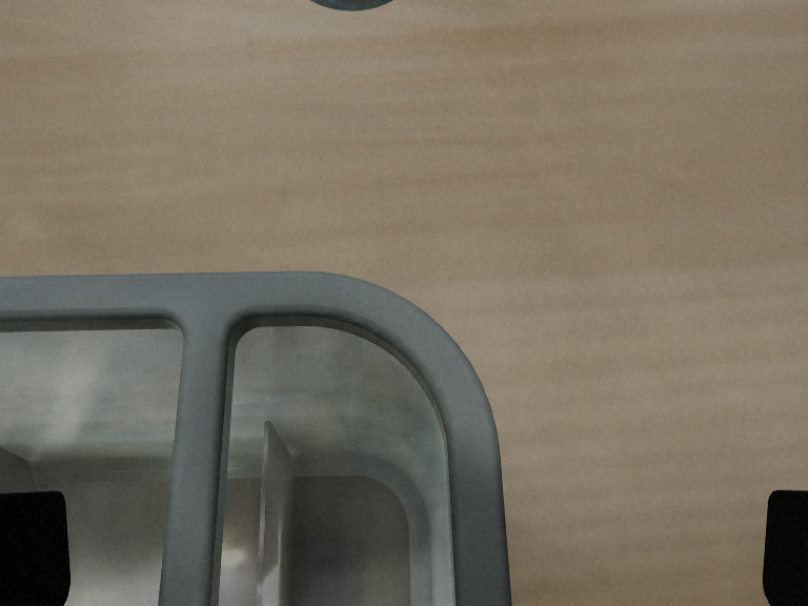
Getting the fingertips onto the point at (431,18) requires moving one centimetre right, eleven centimetres up and eighteen centimetres forward.
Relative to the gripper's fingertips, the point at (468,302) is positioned two centimetres right, one centimetre up and thirteen centimetres forward.
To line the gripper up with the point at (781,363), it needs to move eleven centimetres right.
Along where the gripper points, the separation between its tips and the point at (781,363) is twelve centimetres.
